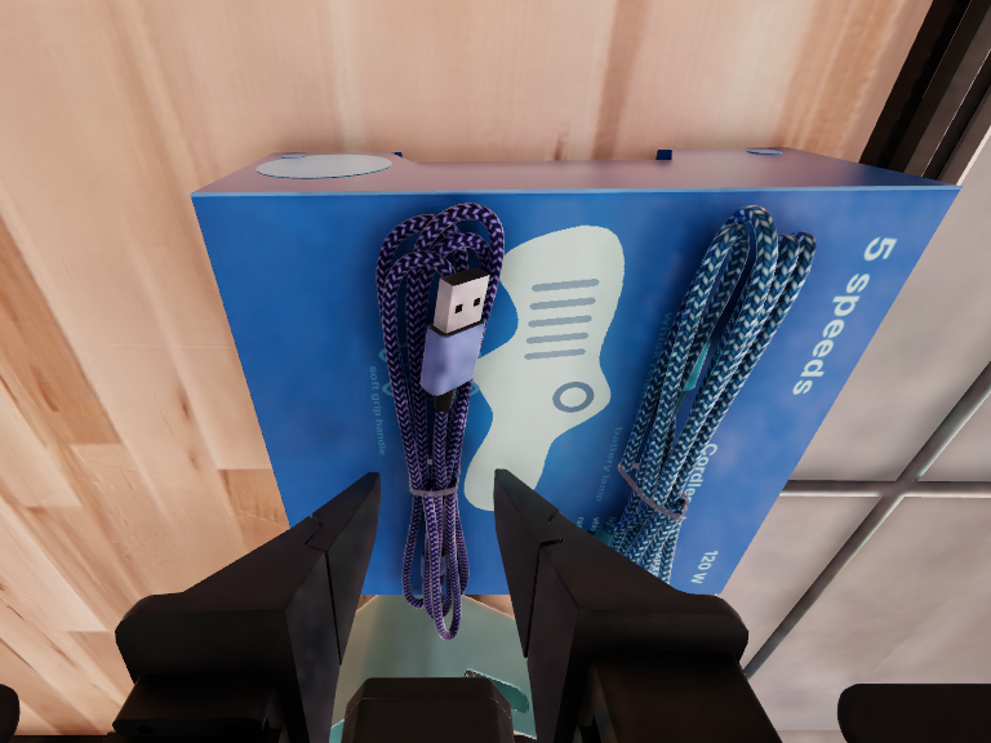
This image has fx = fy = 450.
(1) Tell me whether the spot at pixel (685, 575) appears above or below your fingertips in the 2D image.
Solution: below
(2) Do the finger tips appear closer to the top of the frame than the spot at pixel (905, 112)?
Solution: no
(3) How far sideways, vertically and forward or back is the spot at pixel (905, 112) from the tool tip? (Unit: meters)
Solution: right by 0.155, up by 0.107, forward by 0.054
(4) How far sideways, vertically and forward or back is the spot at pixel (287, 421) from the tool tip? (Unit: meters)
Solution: left by 0.048, up by 0.017, forward by 0.007
